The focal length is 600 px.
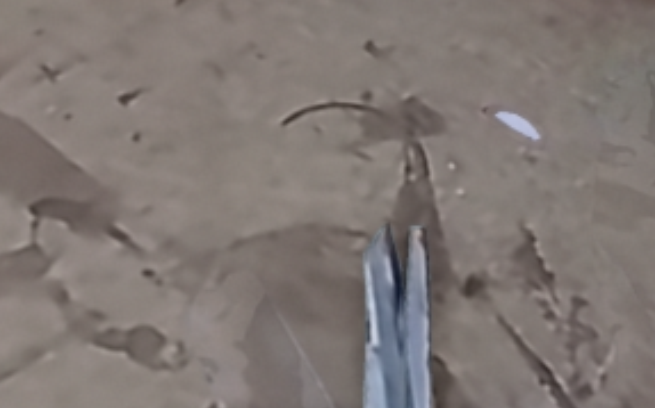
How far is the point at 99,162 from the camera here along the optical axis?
0.797ft

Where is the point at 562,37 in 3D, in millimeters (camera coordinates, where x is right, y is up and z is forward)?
(105, 74, 253)

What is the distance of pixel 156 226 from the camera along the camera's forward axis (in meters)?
0.227

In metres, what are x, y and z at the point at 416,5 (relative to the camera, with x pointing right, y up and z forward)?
(0.042, 0.091, 0.269)

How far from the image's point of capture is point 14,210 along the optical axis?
236mm

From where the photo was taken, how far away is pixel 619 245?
204mm

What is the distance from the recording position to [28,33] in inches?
11.05

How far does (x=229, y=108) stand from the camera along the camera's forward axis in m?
0.250

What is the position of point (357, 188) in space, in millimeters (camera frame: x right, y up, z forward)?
(13, 6, 226)

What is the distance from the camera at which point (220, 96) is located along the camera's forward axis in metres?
0.253

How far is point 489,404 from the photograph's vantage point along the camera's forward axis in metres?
0.184

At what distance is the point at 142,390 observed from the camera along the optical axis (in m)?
0.198

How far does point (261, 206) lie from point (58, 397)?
8.9 cm
